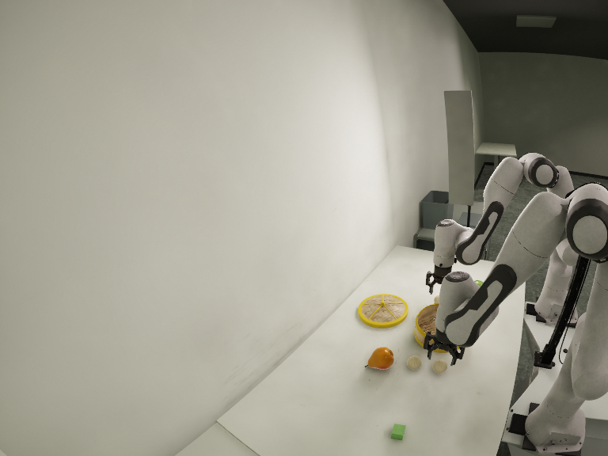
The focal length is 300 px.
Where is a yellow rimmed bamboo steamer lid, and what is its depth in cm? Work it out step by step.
Pixel: (378, 308)
Opposite edges: (357, 311), (408, 311)
Span in the image = 408 − 357 = 51 px
True span ≈ 21.5 cm
Depth = focal length × true span ÷ span in the image = 300 × 21.5 ÷ 51 = 126.5 cm
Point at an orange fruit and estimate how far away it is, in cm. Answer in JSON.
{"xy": [381, 359], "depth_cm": 88.7}
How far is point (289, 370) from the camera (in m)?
0.977
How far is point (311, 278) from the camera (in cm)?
110.5
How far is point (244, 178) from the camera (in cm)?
79.5
